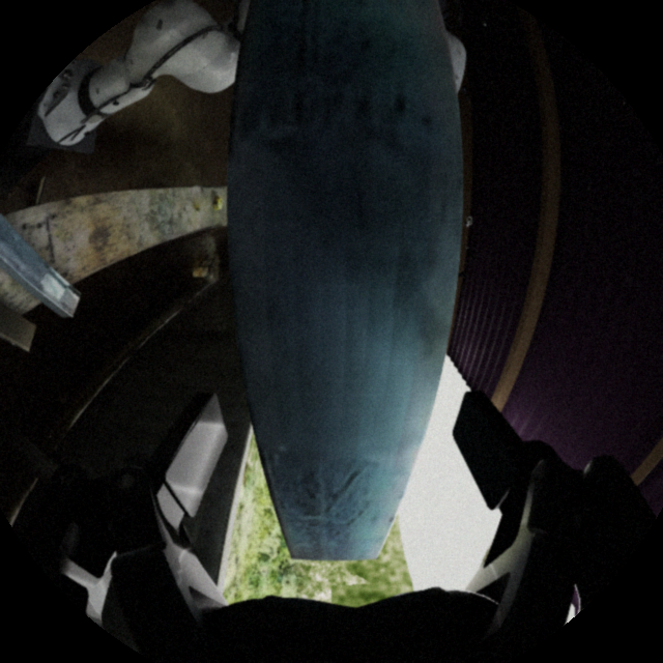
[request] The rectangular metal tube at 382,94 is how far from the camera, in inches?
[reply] 2.2 inches.
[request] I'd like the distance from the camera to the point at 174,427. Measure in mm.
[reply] 61 millimetres.
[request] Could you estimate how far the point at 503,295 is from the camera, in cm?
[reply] 150.5 centimetres.
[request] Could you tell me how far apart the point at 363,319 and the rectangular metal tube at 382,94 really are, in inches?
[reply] 2.9 inches.
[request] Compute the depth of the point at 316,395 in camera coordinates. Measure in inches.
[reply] 3.6 inches.
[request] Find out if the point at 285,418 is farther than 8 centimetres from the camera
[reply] Yes.
